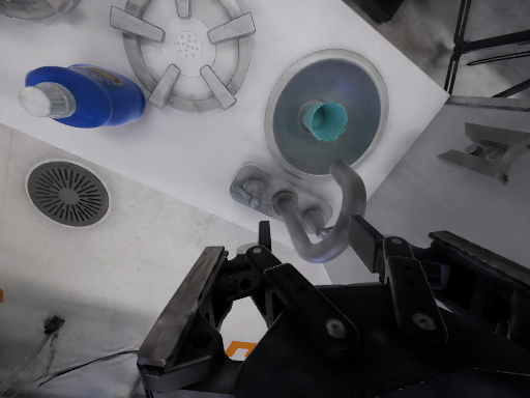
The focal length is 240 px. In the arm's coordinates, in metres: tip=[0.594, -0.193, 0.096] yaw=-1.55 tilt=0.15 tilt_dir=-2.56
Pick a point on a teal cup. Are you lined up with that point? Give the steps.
Teal cup: at (319, 118)
Where the gripper would land: (272, 158)
Error right in the image: about 0.083 m
Error up in the image: about 0.039 m
Image right, in the arm's axes = (cos(yaw), sin(yaw)) = (cos(-1.55), sin(-1.55)) = (0.021, -1.000)
Image up, in the arm's axes = (-sin(yaw), cos(yaw)) = (1.000, 0.021)
Move = error right * image right + error up * image up = 0.083 * (0.021, -1.000) + 0.039 * (1.000, 0.021) = (0.041, -0.082) m
New position = tip + move = (0.594, -0.193) + (0.041, -0.082) = (0.635, -0.275) m
Distance to move = sqrt(0.041^2 + (-0.082)^2) = 0.092 m
Lined up (within 0.02 m)? 0.092 >= 0.02, so no
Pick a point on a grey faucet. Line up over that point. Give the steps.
Grey faucet: at (353, 205)
Where the gripper would land: (272, 158)
Error right in the image: about 0.045 m
Error up in the image: about 0.001 m
Image right, in the arm's axes = (cos(yaw), sin(yaw)) = (cos(-1.55), sin(-1.55)) = (0.021, -1.000)
Image up, in the arm's axes = (-sin(yaw), cos(yaw)) = (1.000, 0.021)
Move = error right * image right + error up * image up = 0.045 * (0.021, -1.000) + 0.001 * (1.000, 0.021) = (0.002, -0.045) m
New position = tip + move = (0.594, -0.193) + (0.002, -0.045) = (0.596, -0.238) m
Distance to move = sqrt(0.002^2 + (-0.045)^2) = 0.045 m
Already lined up (within 0.02 m)? 0.045 >= 0.02, so no
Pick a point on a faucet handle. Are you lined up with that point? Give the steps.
Faucet handle: at (249, 190)
Where the gripper would land: (272, 158)
Error right in the image: about -0.035 m
Error up in the image: about -0.024 m
Image right, in the arm's axes = (cos(yaw), sin(yaw)) = (cos(-1.55), sin(-1.55)) = (0.021, -1.000)
Image up, in the arm's axes = (-sin(yaw), cos(yaw)) = (1.000, 0.021)
Move = error right * image right + error up * image up = -0.035 * (0.021, -1.000) + (-0.024) * (1.000, 0.021) = (-0.025, 0.034) m
New position = tip + move = (0.594, -0.193) + (-0.025, 0.034) = (0.569, -0.159) m
Distance to move = sqrt((-0.025)^2 + 0.034^2) = 0.042 m
Lined up (within 0.02 m)? 0.042 >= 0.02, so no
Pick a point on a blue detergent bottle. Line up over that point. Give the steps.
Blue detergent bottle: at (122, 98)
Where the gripper would land: (272, 158)
Error right in the image: about -0.145 m
Error up in the image: about 0.087 m
Image right, in the arm's axes = (cos(yaw), sin(yaw)) = (cos(-1.55), sin(-1.55)) = (0.021, -1.000)
Image up, in the arm's axes = (-sin(yaw), cos(yaw)) = (1.000, 0.021)
Move = error right * image right + error up * image up = -0.145 * (0.021, -1.000) + 0.087 * (1.000, 0.021) = (0.084, 0.147) m
New position = tip + move = (0.594, -0.193) + (0.084, 0.147) = (0.678, -0.046) m
Distance to move = sqrt(0.084^2 + 0.147^2) = 0.169 m
Already lined up (within 0.02 m)? 0.169 >= 0.02, so no
